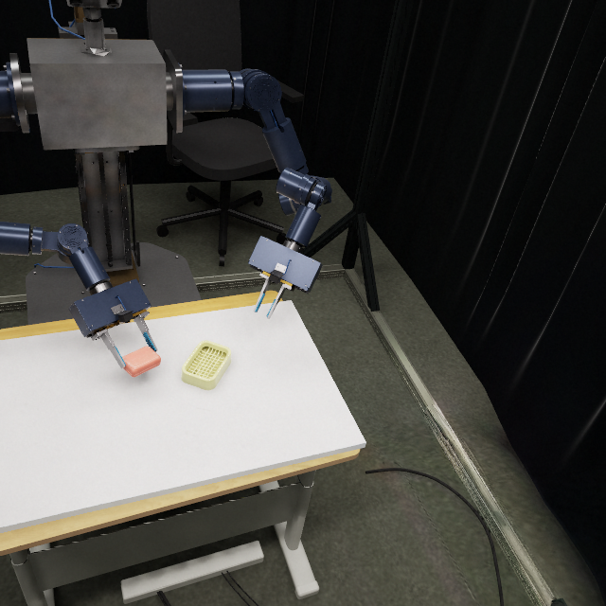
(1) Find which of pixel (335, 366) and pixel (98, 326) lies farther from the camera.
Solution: Pixel (335, 366) is further away.
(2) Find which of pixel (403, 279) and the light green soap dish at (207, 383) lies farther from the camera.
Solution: Pixel (403, 279) is further away.
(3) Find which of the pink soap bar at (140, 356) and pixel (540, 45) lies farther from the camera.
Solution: Pixel (540, 45) is further away.
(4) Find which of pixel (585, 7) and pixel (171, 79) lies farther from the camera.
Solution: Pixel (585, 7) is further away.
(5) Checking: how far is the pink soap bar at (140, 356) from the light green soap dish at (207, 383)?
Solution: Around 0.16 m.
